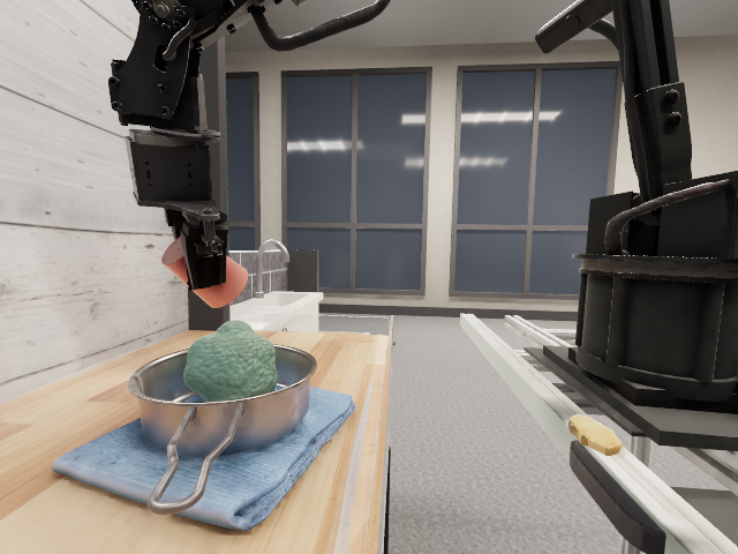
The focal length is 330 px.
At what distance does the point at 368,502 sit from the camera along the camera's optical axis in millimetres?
138

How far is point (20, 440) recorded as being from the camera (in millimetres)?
178

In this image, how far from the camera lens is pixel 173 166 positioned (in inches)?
8.49

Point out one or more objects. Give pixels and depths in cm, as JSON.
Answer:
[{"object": "cup", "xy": [233, 271], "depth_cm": 27.1}, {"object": "silver metal pan", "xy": [186, 439], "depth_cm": 14.7}]

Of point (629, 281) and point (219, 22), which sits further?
point (629, 281)

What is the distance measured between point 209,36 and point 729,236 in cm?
31.4

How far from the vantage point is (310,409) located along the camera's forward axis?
200mm

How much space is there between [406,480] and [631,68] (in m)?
1.105

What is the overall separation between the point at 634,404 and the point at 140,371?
0.287 m

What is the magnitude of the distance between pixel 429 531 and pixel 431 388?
882mm

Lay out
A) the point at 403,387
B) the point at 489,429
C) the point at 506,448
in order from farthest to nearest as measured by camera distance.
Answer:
the point at 403,387 → the point at 489,429 → the point at 506,448

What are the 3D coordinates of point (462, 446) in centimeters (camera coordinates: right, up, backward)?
(34.1, -61.3, -120.1)

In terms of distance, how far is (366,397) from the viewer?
9.29 inches

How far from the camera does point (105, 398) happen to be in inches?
8.95

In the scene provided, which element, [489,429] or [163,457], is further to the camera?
[489,429]

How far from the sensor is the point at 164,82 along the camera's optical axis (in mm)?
193

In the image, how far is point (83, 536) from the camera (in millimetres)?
120

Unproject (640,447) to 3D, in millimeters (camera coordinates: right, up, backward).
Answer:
(424, -266, -517)
